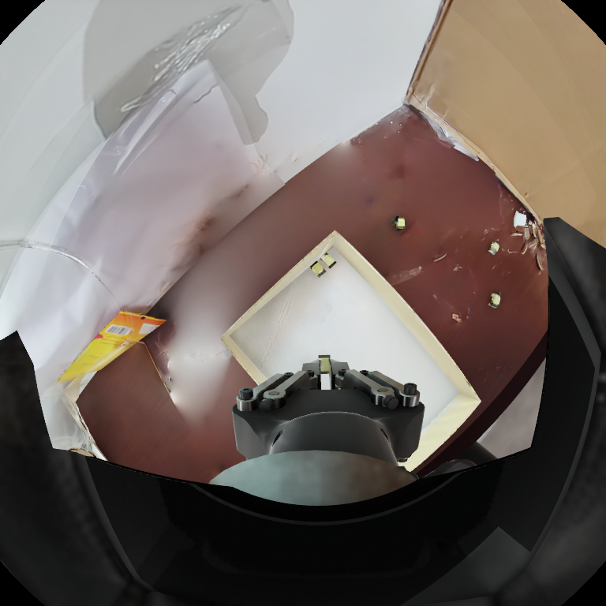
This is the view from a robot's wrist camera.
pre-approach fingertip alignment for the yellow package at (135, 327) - Left 224 mm, up 16 mm
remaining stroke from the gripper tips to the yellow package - 42 mm
